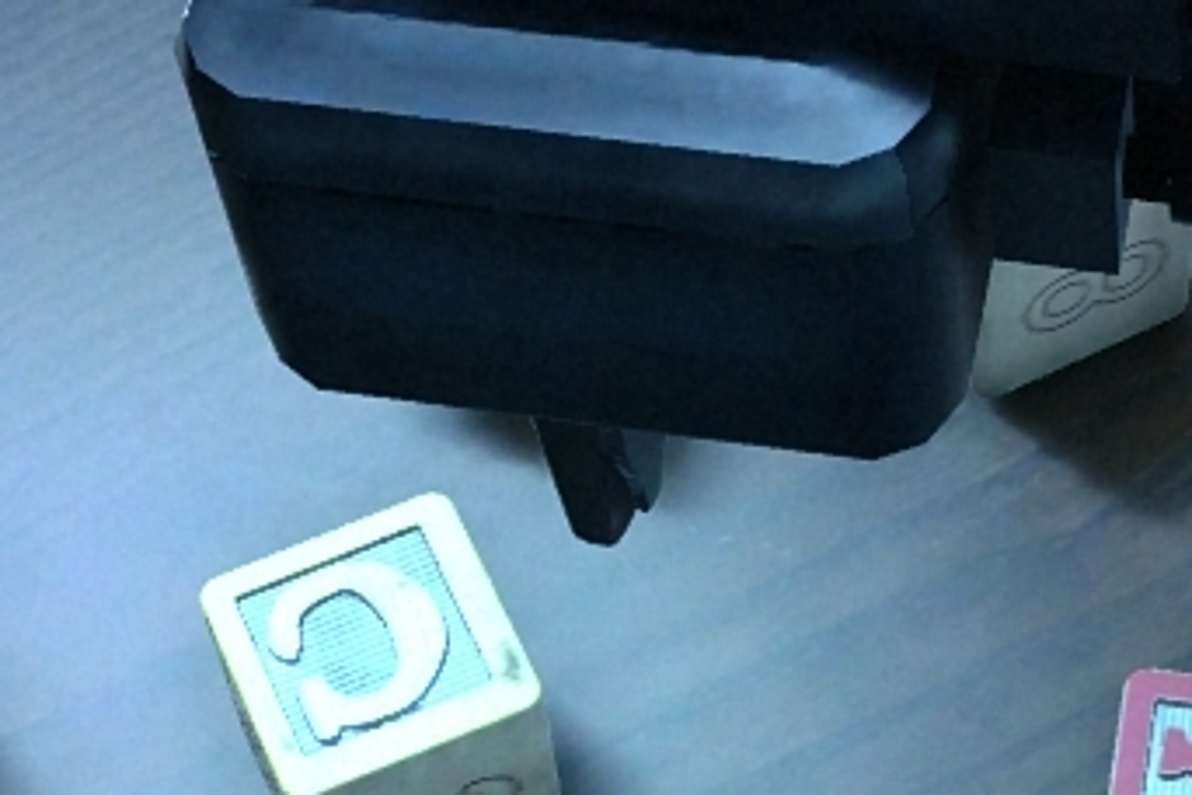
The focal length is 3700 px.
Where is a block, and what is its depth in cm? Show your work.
Pixel: (437, 720)
Edges: (254, 758), (522, 646)
Size in pixels = √((522 − 254)² + (758 − 646)²) = 290 px
Actual size ≈ 3.3 cm
Distance from the camera = focal length × actual size / size in pixels = 3700 × 3.3 / 290 = 42.1 cm
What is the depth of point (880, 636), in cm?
43.5
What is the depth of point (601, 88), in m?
0.190
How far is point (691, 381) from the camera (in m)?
0.201
